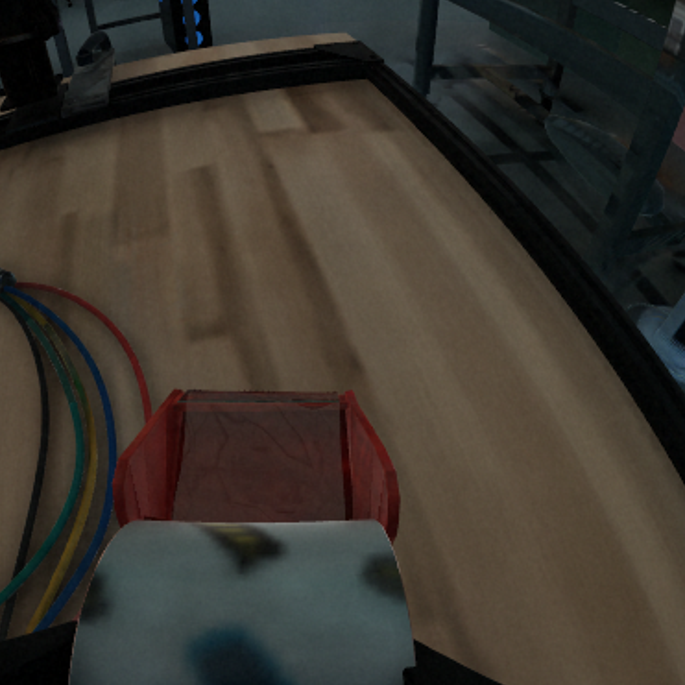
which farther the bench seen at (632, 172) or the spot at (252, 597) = bench seen at (632, 172)
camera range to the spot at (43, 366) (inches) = 9.9
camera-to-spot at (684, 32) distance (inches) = 27.8
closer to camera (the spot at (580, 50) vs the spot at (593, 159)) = spot at (580, 50)
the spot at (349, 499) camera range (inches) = 5.8
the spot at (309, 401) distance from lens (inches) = 5.7
